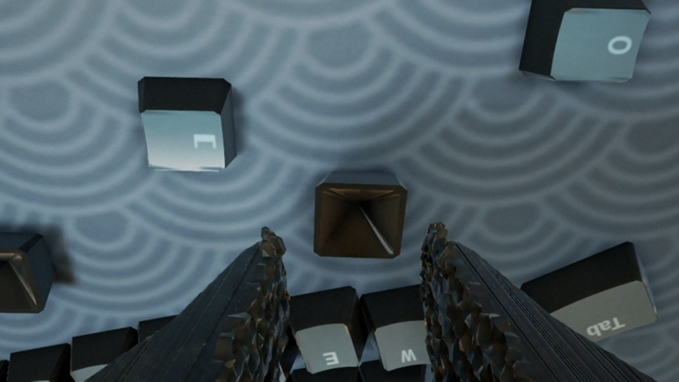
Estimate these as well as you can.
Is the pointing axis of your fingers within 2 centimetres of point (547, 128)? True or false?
False
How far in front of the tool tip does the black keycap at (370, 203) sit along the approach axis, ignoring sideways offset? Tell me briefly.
The black keycap at (370, 203): 2.4 centimetres.
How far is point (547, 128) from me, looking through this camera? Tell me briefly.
I'd say 12.0 centimetres.
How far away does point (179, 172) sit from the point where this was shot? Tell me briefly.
12.5 centimetres or so.
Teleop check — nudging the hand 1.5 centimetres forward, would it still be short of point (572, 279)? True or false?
True
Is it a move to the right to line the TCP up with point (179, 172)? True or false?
False
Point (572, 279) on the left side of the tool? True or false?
False
